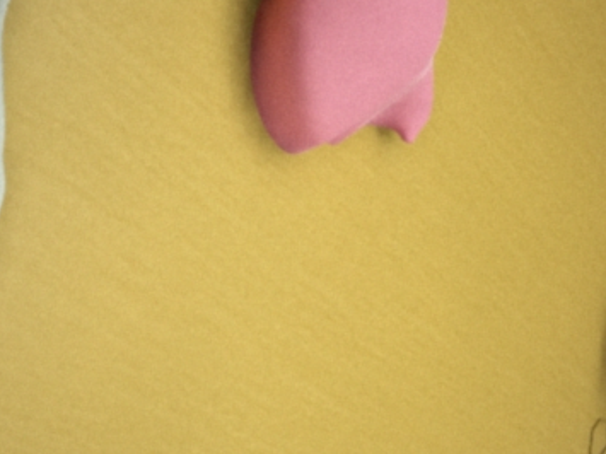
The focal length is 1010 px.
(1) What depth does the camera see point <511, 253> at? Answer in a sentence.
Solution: It's 65.5 centimetres away.
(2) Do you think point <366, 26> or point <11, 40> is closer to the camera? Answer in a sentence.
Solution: Pretty sure it's point <11, 40>.
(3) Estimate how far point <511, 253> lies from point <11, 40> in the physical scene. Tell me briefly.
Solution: Roughly 39.2 centimetres.
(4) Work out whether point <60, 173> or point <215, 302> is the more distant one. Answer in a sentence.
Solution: My answer is point <215, 302>.
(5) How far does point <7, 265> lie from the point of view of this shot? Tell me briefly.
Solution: Close to 37.2 centimetres.
